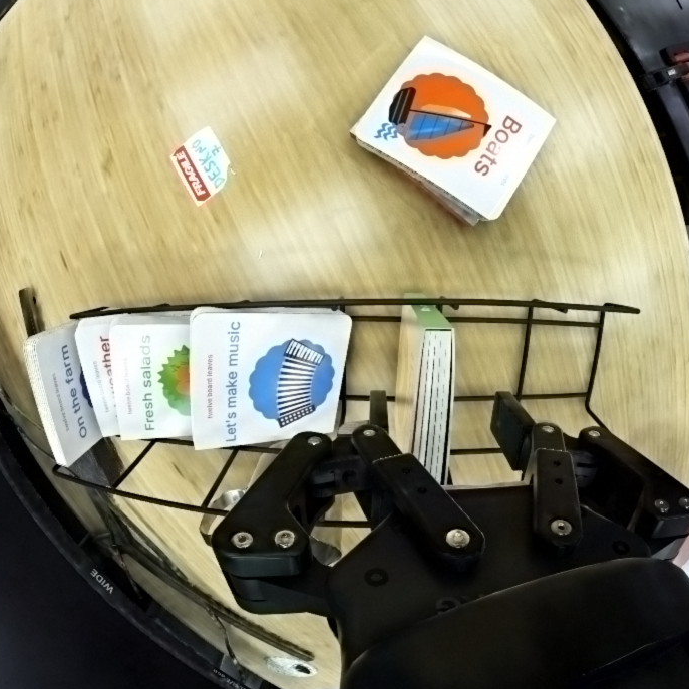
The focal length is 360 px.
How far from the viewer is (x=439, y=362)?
0.142 metres

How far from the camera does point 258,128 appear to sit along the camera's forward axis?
21.3 centimetres

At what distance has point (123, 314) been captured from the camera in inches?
7.86

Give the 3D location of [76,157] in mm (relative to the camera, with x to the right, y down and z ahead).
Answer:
(-241, -165, 224)

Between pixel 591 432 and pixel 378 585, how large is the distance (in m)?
0.098

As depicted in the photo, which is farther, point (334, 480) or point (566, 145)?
point (566, 145)

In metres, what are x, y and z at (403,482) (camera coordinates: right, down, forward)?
(0.015, 0.035, 0.086)

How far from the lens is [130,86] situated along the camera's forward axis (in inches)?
8.07

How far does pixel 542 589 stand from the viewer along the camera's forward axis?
3.3 centimetres

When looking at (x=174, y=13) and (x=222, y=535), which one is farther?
(x=174, y=13)

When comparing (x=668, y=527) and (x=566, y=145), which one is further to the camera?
(x=566, y=145)

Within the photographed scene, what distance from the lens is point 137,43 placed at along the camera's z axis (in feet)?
0.631

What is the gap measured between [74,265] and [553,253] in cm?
39.2

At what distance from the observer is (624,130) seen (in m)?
0.181

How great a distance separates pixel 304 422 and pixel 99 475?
0.233 m

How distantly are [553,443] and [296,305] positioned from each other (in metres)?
0.141

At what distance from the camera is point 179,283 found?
0.816 ft
